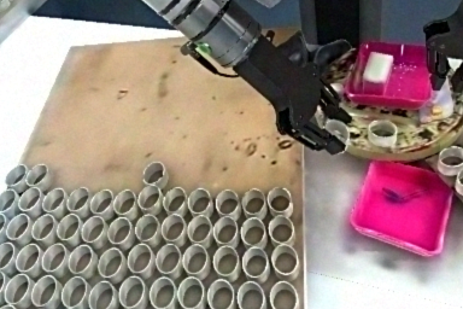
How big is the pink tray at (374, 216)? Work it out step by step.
True size ~ 10.1 cm
Edges: (360, 189), (447, 220)
Size in pixels = sqrt((447 - 360)**2 + (220 - 189)**2) = 92 px
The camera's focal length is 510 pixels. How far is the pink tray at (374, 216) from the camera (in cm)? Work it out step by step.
Distance from the camera = focal length * true size / size in pixels = 510 * 10.1 / 92 = 56.0 cm
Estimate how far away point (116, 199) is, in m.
0.620
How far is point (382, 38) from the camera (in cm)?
110.0
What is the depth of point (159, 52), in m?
0.825
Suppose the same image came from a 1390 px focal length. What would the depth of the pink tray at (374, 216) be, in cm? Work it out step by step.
Distance from the camera = focal length * true size / size in pixels = 1390 * 10.1 / 92 = 152.6 cm
